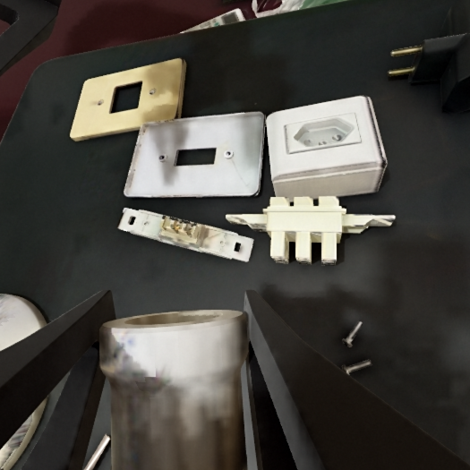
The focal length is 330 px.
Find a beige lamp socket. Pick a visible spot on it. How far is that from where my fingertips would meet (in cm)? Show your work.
Where the fingertips would meet: pixel (179, 306), depth: about 10.2 cm
Beige lamp socket: pixel (198, 410), depth: about 7.3 cm
Ahead = object depth - fingertip depth = 7.3 - 10.2 = -2.9 cm
Right of the fingertips: about 0.7 cm
Down from the fingertips: about 1.5 cm
Straight-line distance = sqrt(ahead^2 + right^2 + down^2) = sqrt((-2.9)^2 + 0.7^2 + 1.5^2) = 3.3 cm
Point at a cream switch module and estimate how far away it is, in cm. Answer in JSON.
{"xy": [288, 225], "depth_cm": 20.3}
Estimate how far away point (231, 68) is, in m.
0.320
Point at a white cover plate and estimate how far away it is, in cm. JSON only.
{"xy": [236, 180], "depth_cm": 26.1}
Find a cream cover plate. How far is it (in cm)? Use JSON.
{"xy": [155, 105], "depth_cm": 32.0}
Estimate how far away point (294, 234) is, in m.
0.208
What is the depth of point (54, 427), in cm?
7.7
